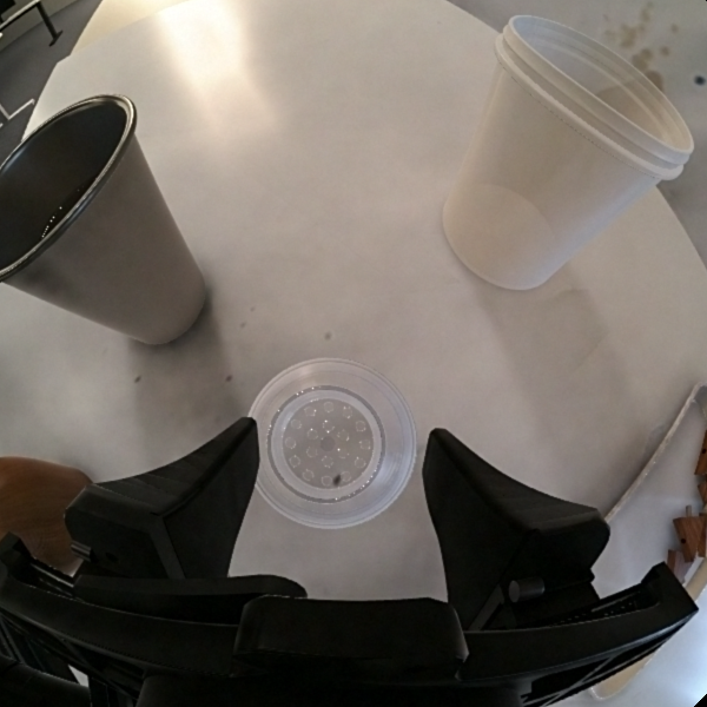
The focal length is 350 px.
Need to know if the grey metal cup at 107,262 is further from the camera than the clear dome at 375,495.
no

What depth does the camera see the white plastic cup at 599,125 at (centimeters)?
7.9 centimeters

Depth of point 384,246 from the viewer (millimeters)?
211 millimeters

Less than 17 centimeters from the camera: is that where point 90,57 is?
no

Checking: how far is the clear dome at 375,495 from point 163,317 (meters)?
0.133 meters

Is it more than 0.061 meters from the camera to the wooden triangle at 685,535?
yes

